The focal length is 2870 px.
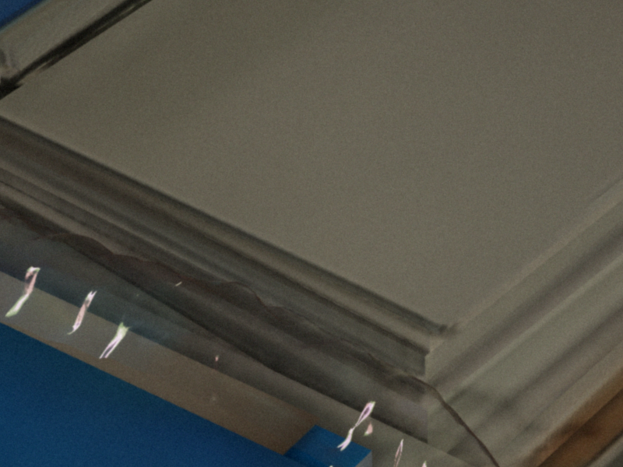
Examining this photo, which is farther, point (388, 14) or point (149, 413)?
point (388, 14)

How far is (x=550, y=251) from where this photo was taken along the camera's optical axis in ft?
3.903

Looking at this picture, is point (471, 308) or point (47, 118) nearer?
point (471, 308)

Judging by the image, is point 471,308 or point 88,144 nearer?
point 471,308

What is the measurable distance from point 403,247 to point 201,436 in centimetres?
11.3

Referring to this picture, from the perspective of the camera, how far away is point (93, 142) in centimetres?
123.2

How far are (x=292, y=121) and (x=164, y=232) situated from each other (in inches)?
2.95

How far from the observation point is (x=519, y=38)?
1286mm

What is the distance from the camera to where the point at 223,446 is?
114.0cm

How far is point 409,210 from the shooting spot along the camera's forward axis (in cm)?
118.6

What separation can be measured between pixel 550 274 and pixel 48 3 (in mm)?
261

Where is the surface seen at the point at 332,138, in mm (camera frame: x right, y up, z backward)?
(9, 40, -1228)

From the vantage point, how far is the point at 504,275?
1153mm

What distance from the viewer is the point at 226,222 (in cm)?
118.4

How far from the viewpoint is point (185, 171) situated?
121.2cm

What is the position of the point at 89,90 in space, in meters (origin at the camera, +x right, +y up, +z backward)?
(-0.098, 0.063, -1.264)

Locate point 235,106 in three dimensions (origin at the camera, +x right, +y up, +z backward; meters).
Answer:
(-0.033, 0.055, -1.250)

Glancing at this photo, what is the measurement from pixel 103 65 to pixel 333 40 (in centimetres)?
10.4

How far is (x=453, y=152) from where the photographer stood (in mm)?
1219

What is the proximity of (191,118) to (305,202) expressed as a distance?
3.17 inches

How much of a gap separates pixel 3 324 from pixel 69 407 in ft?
0.205
